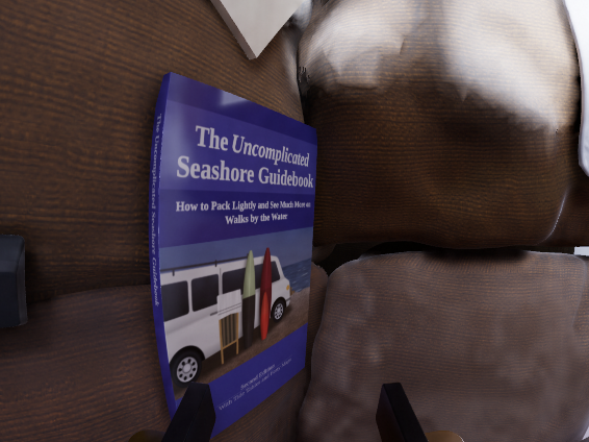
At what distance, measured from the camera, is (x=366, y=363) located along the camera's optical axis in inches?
9.20

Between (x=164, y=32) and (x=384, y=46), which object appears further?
(x=384, y=46)

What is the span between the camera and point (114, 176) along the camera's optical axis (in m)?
0.116

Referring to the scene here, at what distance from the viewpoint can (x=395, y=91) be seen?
0.617ft

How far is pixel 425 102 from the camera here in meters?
0.182

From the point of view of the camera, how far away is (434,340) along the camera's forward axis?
0.216 meters

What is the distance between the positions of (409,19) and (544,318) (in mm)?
280

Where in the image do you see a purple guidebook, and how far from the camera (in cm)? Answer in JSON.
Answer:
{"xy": [242, 252], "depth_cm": 18.1}

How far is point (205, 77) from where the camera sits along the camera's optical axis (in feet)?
0.481

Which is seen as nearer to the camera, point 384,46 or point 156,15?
point 156,15

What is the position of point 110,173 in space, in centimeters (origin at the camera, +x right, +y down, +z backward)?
(-8.4, -2.0, -11.4)

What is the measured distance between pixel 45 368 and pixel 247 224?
14.8cm

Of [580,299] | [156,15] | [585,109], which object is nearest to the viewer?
[156,15]

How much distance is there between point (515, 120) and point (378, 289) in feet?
0.585

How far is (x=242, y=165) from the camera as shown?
0.567 ft

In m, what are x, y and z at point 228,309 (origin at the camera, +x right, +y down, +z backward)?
(-0.041, 0.055, -0.173)

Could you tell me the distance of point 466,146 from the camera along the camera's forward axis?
18.7 centimetres

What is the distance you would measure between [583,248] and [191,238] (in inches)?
26.62
